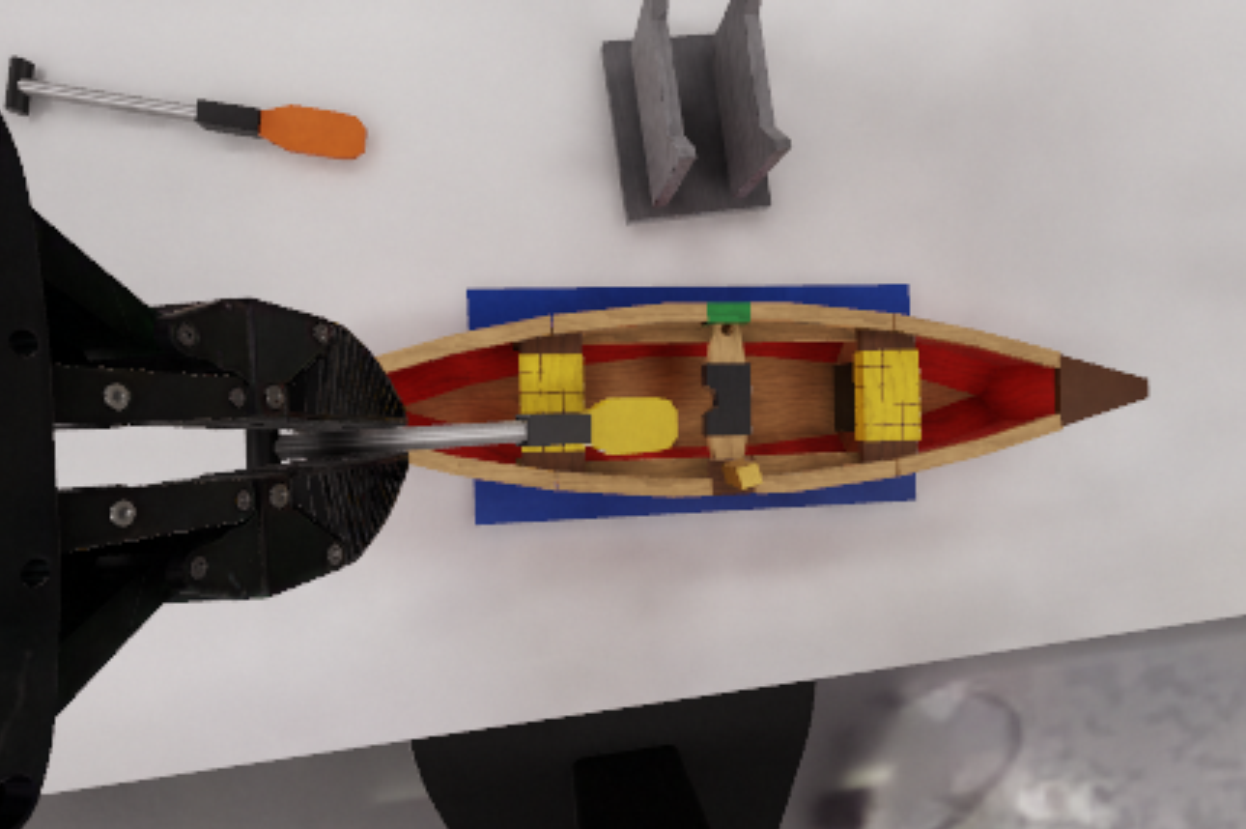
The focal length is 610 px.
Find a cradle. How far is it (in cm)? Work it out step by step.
Pixel: (685, 117)
Edge pixels: (686, 34), (712, 217)
Size in pixels = sqrt((712 - 686)**2 + (217 - 34)**2) = 185 px
Actual size ~ 10.3 cm
Depth = focal length * actual size / size in pixels = 610 * 10.3 / 185 = 34.0 cm
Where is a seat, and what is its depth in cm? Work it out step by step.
Pixel: (879, 366)
Edge pixels: (888, 330), (888, 457)
Size in pixels = 457 - 330 = 127 px
Actual size ~ 6.5 cm
Depth = focal length * actual size / size in pixels = 610 * 6.5 / 127 = 31.2 cm
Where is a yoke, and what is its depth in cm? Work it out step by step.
Pixel: (734, 407)
Edge pixels: (725, 334), (725, 457)
Size in pixels = 457 - 334 = 123 px
Actual size ~ 6.1 cm
Depth = focal length * actual size / size in pixels = 610 * 6.1 / 123 = 30.3 cm
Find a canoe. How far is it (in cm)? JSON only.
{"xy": [1001, 395], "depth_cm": 35.3}
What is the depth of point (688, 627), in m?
0.355
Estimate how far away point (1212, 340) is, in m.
0.398
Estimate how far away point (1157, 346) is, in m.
0.393
